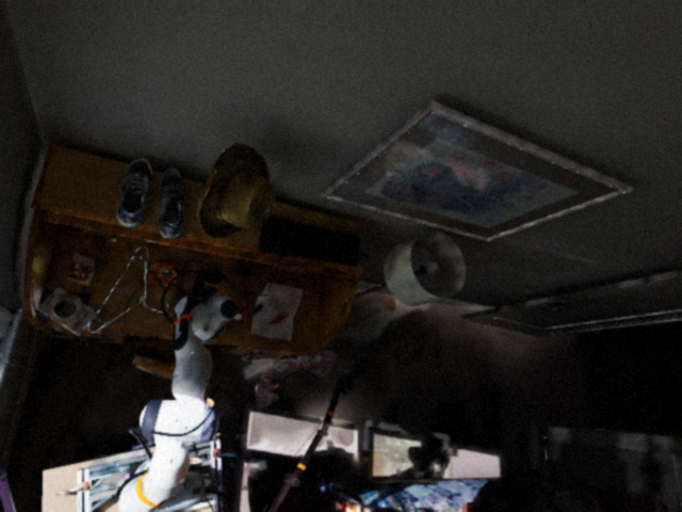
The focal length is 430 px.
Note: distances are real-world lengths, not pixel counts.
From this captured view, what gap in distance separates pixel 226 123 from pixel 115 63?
0.339 meters

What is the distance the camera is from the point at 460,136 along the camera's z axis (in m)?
1.325

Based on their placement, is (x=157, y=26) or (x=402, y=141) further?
(x=402, y=141)

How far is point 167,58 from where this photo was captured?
44.34 inches

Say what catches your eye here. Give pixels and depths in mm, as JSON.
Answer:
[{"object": "sneaker", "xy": [171, 190], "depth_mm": 1546}, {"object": "hat", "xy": [231, 180], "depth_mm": 1301}, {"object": "paper sheet", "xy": [274, 308], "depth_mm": 2128}, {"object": "black keyboard", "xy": [310, 241], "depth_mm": 1811}]

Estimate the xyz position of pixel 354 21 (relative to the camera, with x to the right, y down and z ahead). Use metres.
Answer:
(0.030, -0.534, 0.989)

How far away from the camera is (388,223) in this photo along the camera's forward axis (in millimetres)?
2077

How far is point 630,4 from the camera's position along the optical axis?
0.913m

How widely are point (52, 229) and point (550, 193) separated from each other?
188.0 centimetres

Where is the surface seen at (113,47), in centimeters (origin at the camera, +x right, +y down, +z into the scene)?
(-57.8, -52.9, 110.1)

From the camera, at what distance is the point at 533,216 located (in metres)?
1.862

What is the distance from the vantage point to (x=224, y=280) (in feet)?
6.737

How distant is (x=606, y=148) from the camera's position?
140.7cm

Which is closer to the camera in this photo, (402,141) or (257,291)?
(402,141)

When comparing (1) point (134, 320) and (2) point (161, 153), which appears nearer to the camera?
(2) point (161, 153)

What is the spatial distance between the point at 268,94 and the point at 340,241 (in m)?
0.778

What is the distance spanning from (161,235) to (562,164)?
4.570 feet

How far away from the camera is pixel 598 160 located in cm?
147.4
